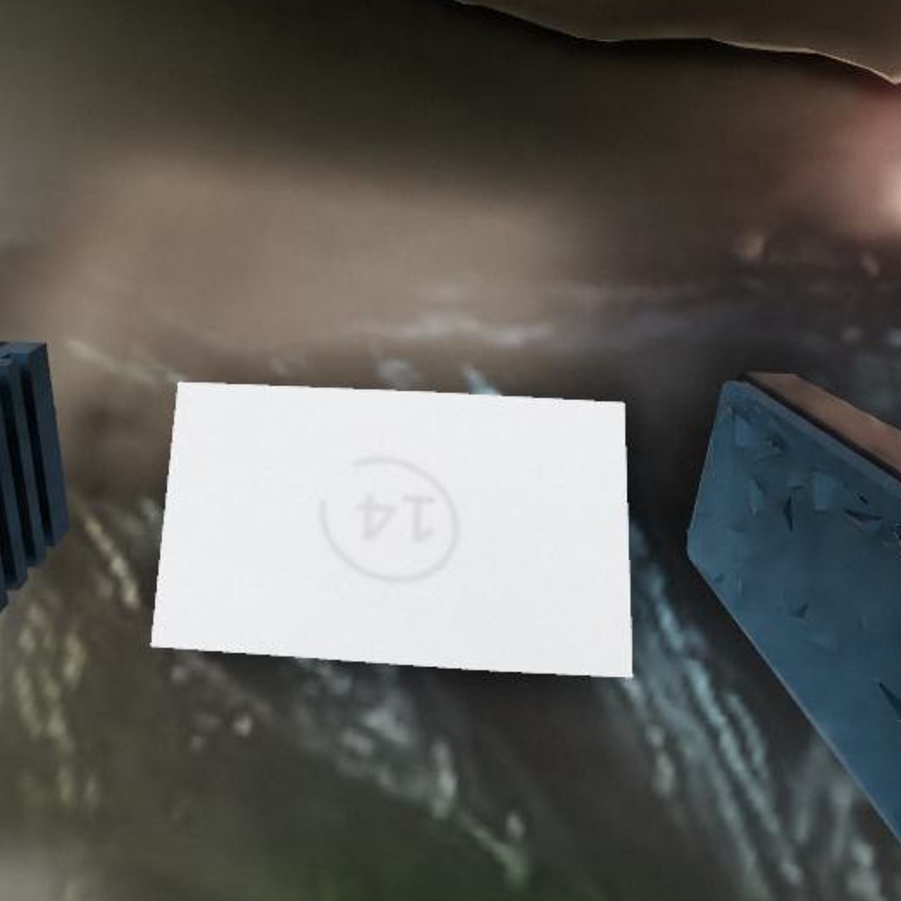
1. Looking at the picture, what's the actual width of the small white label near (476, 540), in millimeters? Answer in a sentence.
To fit around the small white label near (476, 540), the fingers should spread 34 millimeters.
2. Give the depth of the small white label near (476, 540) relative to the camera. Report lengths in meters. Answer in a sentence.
The small white label near (476, 540) lies at roughly 0.083 meters from the camera.
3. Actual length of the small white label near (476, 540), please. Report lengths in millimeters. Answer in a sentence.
The span of the small white label near (476, 540) along its longest direction is 60 millimeters.
